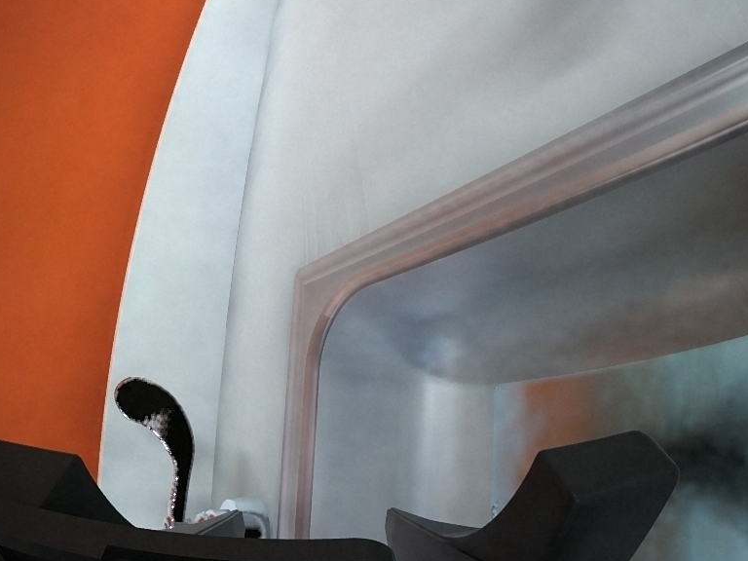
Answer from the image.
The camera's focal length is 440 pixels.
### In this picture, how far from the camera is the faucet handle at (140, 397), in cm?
24.4 cm

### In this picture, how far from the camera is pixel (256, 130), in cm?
48.6 cm

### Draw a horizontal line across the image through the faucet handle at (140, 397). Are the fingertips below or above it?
below

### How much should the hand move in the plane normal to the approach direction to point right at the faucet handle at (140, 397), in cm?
left 10.5 cm, down 2.0 cm

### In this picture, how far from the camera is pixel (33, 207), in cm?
34.7 cm

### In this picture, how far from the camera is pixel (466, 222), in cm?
19.0 cm

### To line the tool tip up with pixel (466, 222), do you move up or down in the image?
up

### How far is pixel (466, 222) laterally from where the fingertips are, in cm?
right 6.9 cm

